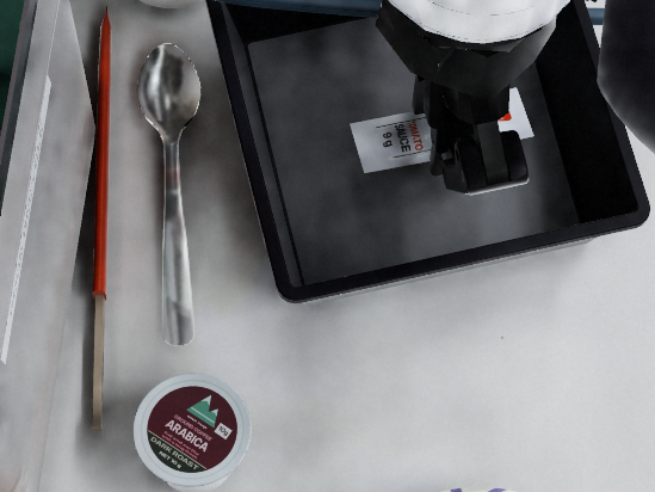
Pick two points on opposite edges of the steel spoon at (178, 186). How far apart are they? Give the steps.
True size ≈ 14.3 cm
Edge pixels: (163, 43), (194, 330)
Apparent size = √((194 - 163)² + (330 - 43)²) = 289 px
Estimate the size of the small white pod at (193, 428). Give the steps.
True size ≈ 5.0 cm
Edge pixels: (157, 476), (227, 383)
Apparent size = √((227 - 157)² + (476 - 383)²) = 116 px
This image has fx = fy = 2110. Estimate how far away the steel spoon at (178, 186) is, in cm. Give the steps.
Distance = focal length · true size / apparent size = 2110 · 14.3 / 289 = 104.4 cm
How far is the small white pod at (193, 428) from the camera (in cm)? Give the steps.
Distance = focal length · true size / apparent size = 2110 · 5.0 / 116 = 90.9 cm
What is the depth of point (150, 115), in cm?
100.3
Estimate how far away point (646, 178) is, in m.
1.02
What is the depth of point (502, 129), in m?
0.99
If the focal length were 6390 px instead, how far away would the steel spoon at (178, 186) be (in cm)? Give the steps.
Distance = focal length · true size / apparent size = 6390 · 14.3 / 289 = 316.2 cm
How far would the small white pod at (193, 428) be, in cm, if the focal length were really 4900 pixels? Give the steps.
Distance = focal length · true size / apparent size = 4900 · 5.0 / 116 = 211.2 cm
